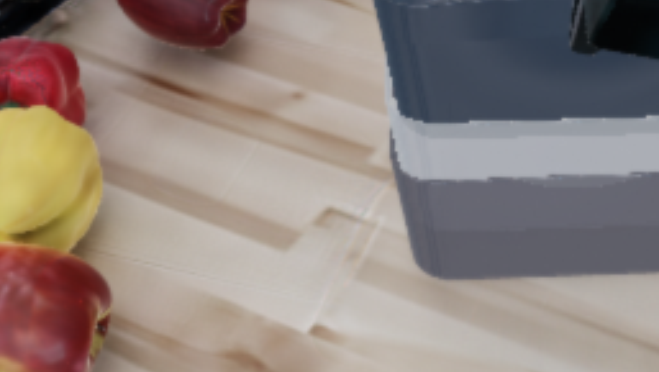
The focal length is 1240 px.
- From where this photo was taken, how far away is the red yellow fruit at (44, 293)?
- 61.1 cm
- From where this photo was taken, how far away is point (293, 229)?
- 72.3 cm
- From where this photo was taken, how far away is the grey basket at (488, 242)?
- 65.3 cm
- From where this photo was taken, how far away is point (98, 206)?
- 75.3 cm
